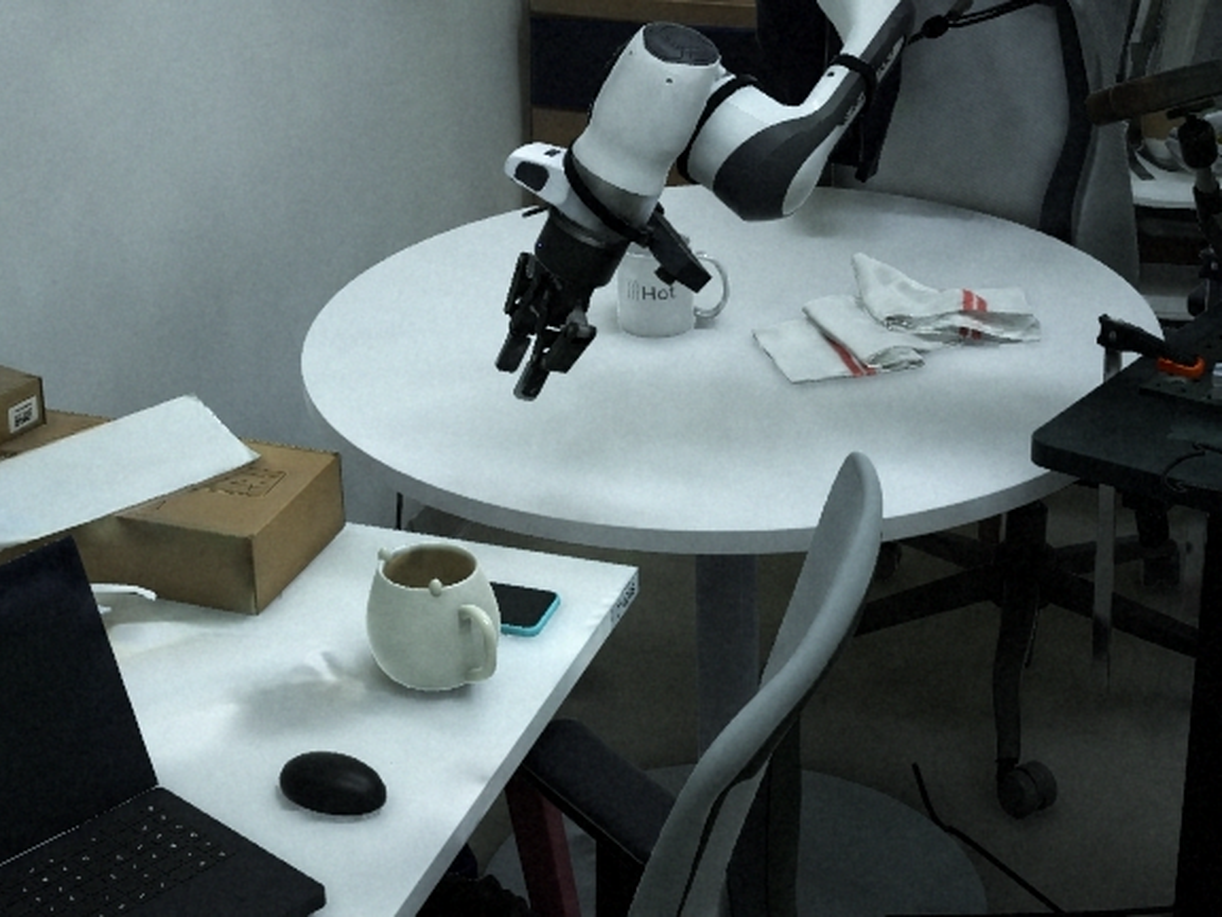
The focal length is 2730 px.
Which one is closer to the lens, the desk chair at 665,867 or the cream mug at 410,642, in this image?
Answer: The desk chair.
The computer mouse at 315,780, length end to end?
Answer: About 0.09 meters.
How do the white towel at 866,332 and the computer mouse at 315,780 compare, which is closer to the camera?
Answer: The computer mouse.
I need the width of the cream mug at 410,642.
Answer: About 0.11 meters.
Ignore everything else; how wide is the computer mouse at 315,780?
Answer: About 0.05 meters.
